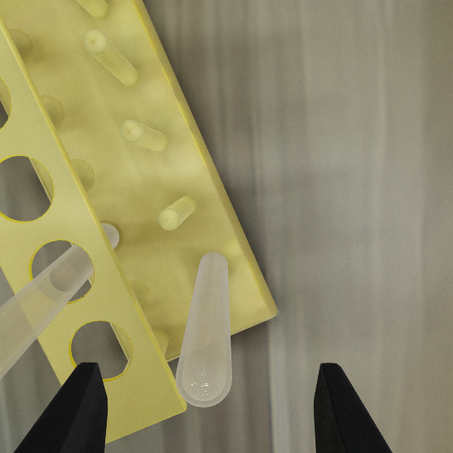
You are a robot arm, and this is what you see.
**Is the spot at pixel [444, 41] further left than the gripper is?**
nope

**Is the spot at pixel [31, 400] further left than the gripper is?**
yep

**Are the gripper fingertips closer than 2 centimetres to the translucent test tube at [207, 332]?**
nope

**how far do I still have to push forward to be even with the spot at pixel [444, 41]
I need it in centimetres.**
20.5 centimetres

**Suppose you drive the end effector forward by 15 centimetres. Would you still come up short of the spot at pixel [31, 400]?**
nope

